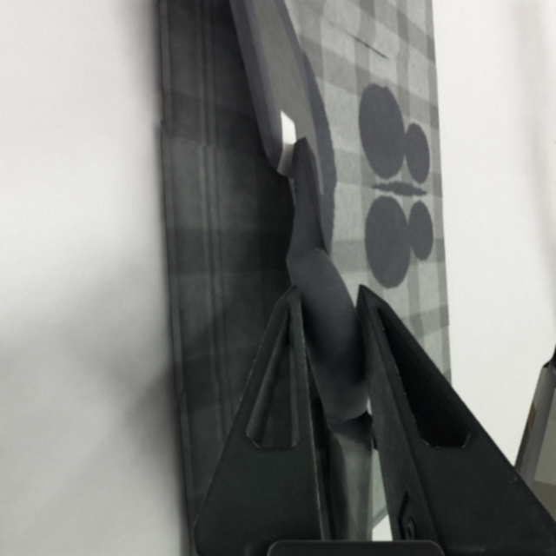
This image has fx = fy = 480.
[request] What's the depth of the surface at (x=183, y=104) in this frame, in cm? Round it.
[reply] About 14 centimetres
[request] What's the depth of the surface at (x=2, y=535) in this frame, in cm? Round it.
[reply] About 11 centimetres
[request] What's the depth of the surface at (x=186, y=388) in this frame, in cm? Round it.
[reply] About 14 centimetres
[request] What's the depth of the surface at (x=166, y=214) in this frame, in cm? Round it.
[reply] About 14 centimetres
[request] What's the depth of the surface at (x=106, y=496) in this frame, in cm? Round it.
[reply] About 13 centimetres
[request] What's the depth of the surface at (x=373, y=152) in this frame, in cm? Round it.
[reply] About 22 centimetres
